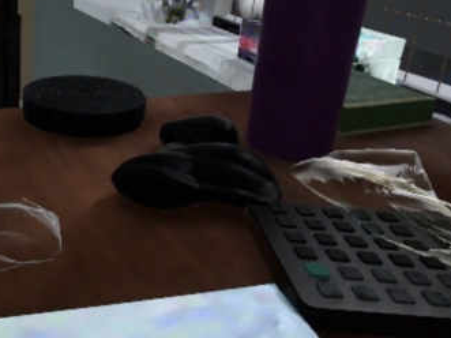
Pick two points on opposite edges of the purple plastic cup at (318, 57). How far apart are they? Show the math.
True size ≈ 7.9 cm
Edges: (257, 50), (354, 62)
Apparent size = √((354 − 257)² + (62 − 50)²) = 98 px
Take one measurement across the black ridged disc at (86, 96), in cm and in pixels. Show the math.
True size ≈ 11.7 cm
Edges: (23, 91), (147, 101)
Apparent size = √((147 − 23)² + (101 − 91)²) = 124 px
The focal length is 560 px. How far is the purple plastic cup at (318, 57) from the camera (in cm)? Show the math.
Distance from the camera = focal length × true size ÷ apparent size = 560 × 7.9 ÷ 98 = 45.1 cm
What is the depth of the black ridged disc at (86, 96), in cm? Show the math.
Distance from the camera = focal length × true size ÷ apparent size = 560 × 11.7 ÷ 124 = 52.8 cm
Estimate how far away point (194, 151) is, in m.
0.416
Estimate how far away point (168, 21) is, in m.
1.339
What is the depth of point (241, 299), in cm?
28.4
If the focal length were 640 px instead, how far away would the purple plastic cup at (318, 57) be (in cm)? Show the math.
Distance from the camera = focal length × true size ÷ apparent size = 640 × 7.9 ÷ 98 = 51.6 cm
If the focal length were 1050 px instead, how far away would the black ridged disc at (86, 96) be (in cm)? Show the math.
Distance from the camera = focal length × true size ÷ apparent size = 1050 × 11.7 ÷ 124 = 99.1 cm
